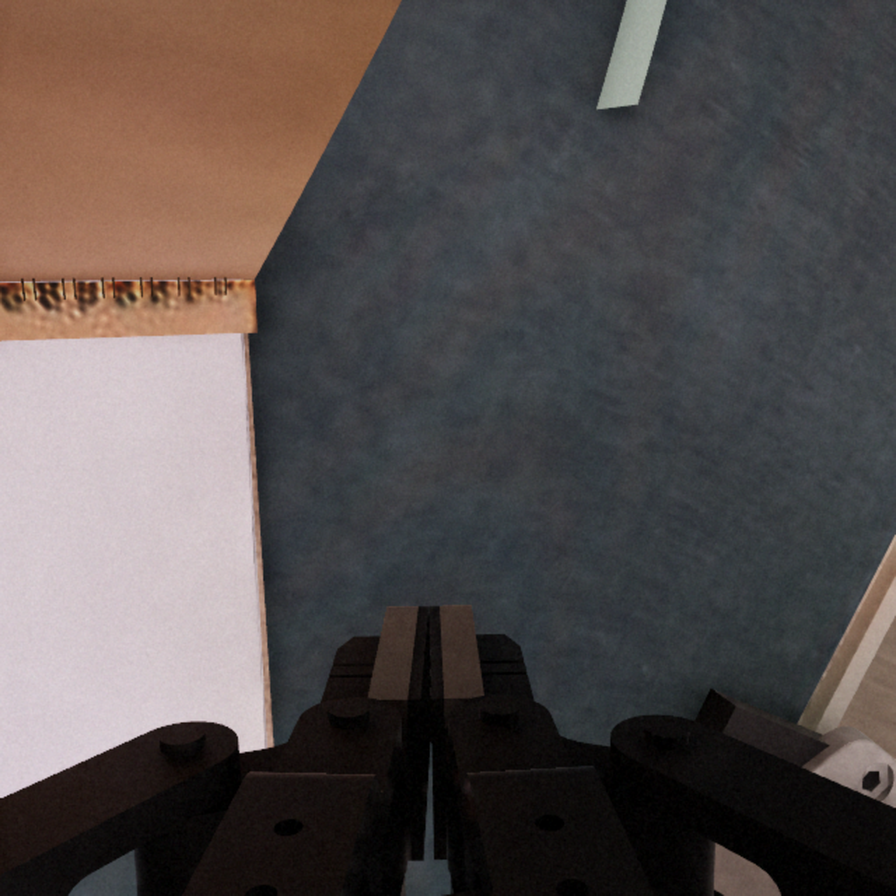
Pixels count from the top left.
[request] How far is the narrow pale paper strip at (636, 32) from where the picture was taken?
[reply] Around 28.1 cm
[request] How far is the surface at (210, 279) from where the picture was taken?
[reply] Around 25.2 cm
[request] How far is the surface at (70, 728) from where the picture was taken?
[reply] Around 26.2 cm
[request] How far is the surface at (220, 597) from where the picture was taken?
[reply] Around 26.9 cm
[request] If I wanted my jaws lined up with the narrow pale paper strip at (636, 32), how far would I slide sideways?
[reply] 5.9 cm to the right
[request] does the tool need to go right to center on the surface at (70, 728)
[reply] No
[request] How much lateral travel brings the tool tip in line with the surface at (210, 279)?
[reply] 5.8 cm to the left
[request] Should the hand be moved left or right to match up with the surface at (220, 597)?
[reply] Left
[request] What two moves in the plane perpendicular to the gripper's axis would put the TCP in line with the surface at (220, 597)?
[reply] 5.9 cm to the left, 2.7 cm down
